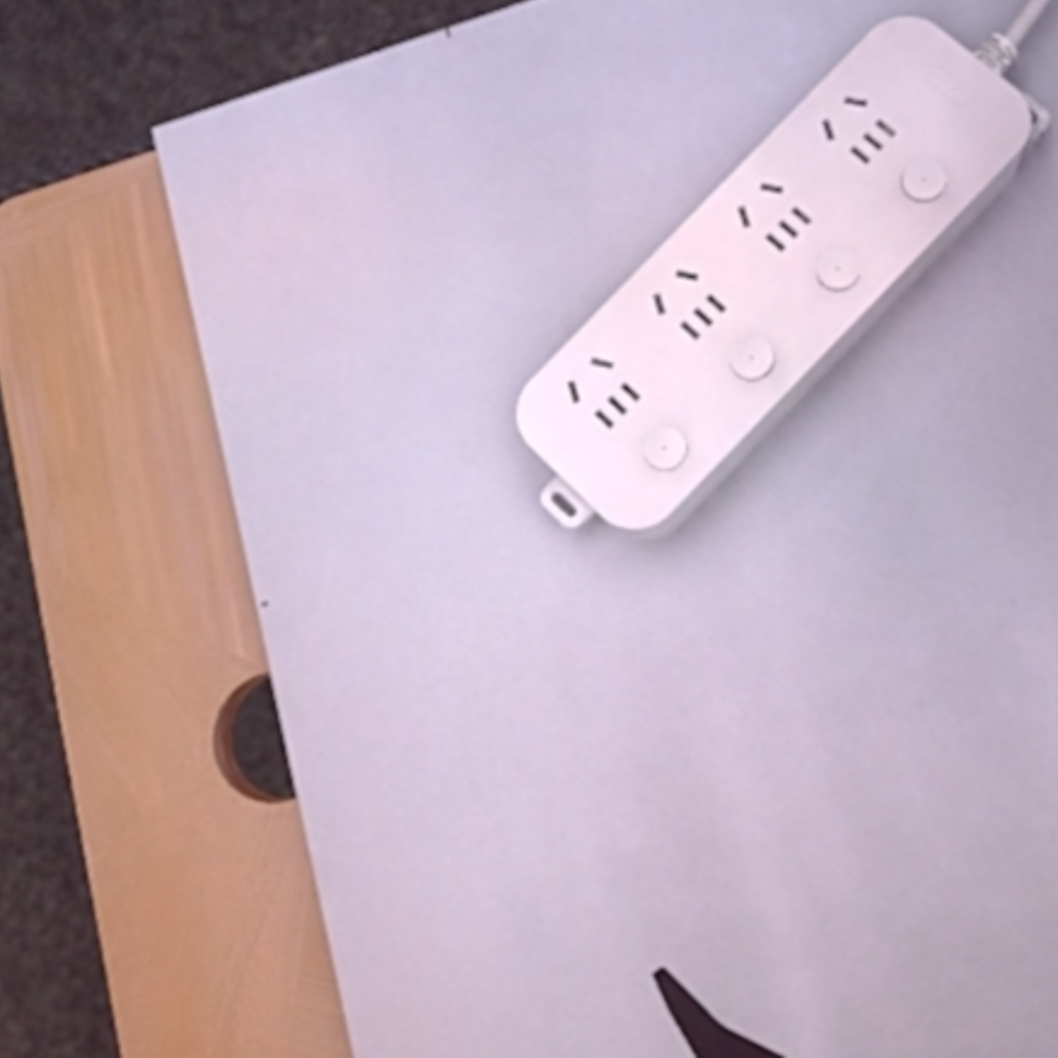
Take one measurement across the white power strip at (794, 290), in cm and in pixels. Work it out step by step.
Physical size ≈ 7.1 cm
Opposite edges: (704, 203), (850, 345)
Size in pixels = √((850 − 704)² + (345 − 203)²) = 204 px
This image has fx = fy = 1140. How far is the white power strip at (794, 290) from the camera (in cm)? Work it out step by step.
Distance = focal length × physical size / size in pixels = 1140 × 7.1 / 204 = 39.7 cm
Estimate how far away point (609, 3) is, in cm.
44.3
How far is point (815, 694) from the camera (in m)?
0.394
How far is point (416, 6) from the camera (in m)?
1.175
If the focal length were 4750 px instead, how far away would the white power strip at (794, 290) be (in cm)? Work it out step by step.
Distance = focal length × physical size / size in pixels = 4750 × 7.1 / 204 = 165.3 cm
